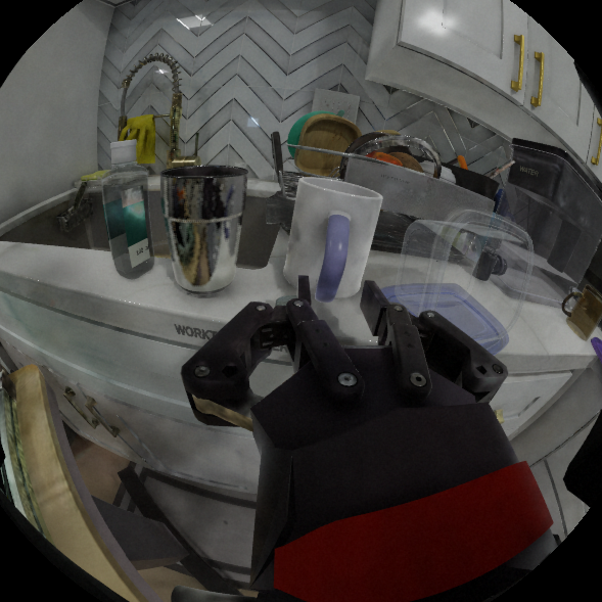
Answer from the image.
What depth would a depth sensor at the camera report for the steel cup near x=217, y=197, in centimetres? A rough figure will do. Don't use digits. fifteen centimetres
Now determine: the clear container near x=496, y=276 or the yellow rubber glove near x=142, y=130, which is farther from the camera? the yellow rubber glove
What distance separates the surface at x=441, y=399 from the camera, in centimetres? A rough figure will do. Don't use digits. seven centimetres
